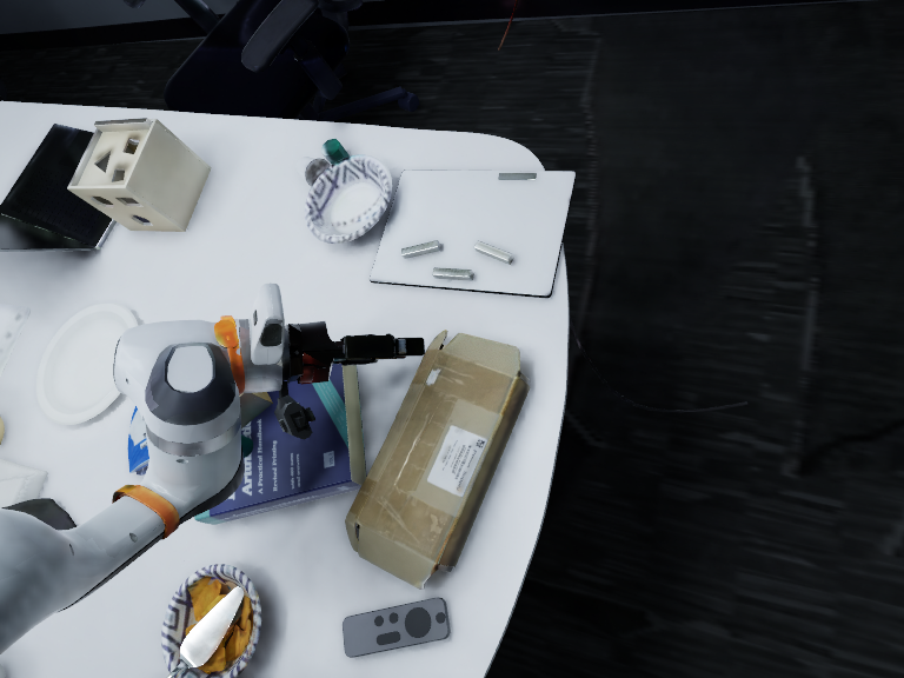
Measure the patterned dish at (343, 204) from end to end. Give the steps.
Actual span ≈ 16.1 cm
Opposite edges: (312, 235), (383, 163)
Span in pixels = sqrt((383 - 312)^2 + (235 - 163)^2) = 101 px
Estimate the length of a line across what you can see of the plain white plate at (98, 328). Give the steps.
Actual span ≈ 22.2 cm
Opposite edges: (67, 424), (99, 302)
Span in pixels = sqrt((99 - 67)^2 + (424 - 302)^2) = 126 px
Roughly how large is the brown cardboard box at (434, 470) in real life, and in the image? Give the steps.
Actual span ≈ 31.7 cm
Opposite edges: (386, 572), (497, 341)
Span in pixels = sqrt((497 - 386)^2 + (572 - 341)^2) = 256 px
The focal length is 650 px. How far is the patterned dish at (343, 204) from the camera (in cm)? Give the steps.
Depth = focal length * actual span / span in pixels = 650 * 16.1 / 101 = 103.6 cm
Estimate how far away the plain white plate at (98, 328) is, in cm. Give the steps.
Depth = focal length * actual span / span in pixels = 650 * 22.2 / 126 = 114.5 cm
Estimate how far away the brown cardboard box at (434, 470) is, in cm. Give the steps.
Depth = focal length * actual span / span in pixels = 650 * 31.7 / 256 = 80.5 cm
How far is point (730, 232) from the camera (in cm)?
164.5
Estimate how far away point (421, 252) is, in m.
0.972
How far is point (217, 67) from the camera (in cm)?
186.8
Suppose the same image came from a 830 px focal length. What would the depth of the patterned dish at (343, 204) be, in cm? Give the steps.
Depth = focal length * actual span / span in pixels = 830 * 16.1 / 101 = 132.3 cm
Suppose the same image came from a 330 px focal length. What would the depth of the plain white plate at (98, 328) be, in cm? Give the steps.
Depth = focal length * actual span / span in pixels = 330 * 22.2 / 126 = 58.1 cm
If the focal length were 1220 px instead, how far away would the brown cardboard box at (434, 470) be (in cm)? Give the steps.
Depth = focal length * actual span / span in pixels = 1220 * 31.7 / 256 = 151.1 cm
